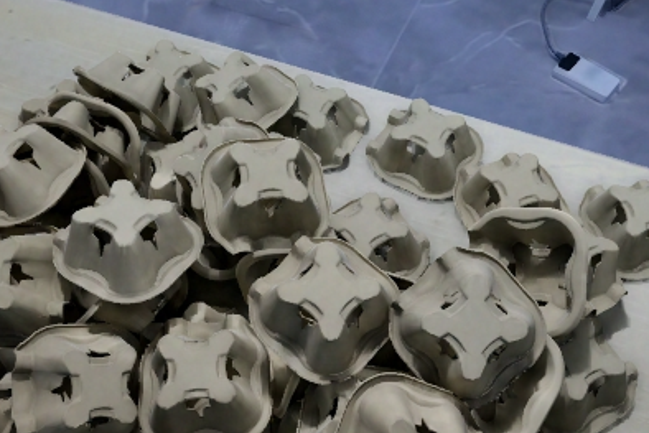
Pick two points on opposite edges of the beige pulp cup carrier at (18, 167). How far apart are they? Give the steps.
Actual size ≈ 8.3 cm
Edges: (18, 130), (18, 225)
Size in the image = 225 − 130 = 95 px
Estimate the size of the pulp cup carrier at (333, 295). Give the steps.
Actual size ≈ 10.8 cm
Edges: (280, 357), (367, 258)
Size in the image = √((367 − 280)² + (357 − 258)²) = 132 px
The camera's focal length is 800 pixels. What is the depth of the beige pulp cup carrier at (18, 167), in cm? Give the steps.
Depth = focal length × actual size / size in the image = 800 × 8.3 / 95 = 69.9 cm
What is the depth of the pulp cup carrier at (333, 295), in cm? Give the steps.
Depth = focal length × actual size / size in the image = 800 × 10.8 / 132 = 65.5 cm
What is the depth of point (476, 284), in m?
0.587
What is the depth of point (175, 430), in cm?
63.5
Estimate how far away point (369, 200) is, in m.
0.759
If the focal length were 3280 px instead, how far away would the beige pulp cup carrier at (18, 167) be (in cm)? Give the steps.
Depth = focal length × actual size / size in the image = 3280 × 8.3 / 95 = 286.6 cm
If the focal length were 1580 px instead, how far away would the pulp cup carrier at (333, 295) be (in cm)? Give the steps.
Depth = focal length × actual size / size in the image = 1580 × 10.8 / 132 = 129.3 cm
